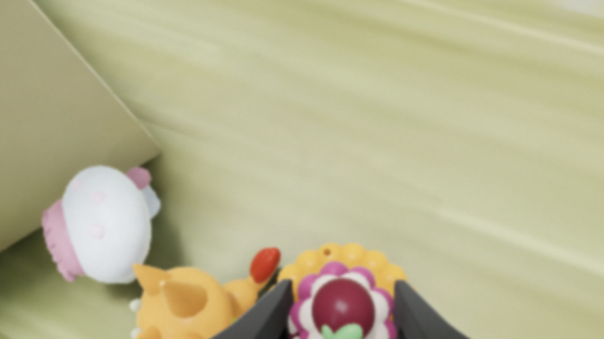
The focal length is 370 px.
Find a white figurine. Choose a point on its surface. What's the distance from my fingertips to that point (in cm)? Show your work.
Where the fingertips would meet: pixel (343, 297), depth ~ 11.7 cm
White figurine: pixel (111, 207), depth ~ 13.5 cm
Ahead = object depth - fingertip depth = 13.5 - 11.7 = 1.8 cm
Right of the fingertips ~ -8.5 cm
Down from the fingertips ~ -2.8 cm
Straight-line distance = sqrt(ahead**2 + right**2 + down**2) = sqrt(1.8**2 + (-8.5)**2 + (-2.8)**2) = 9.1 cm
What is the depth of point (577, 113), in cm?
19.9
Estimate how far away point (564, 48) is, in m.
0.215
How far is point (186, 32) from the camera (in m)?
0.228
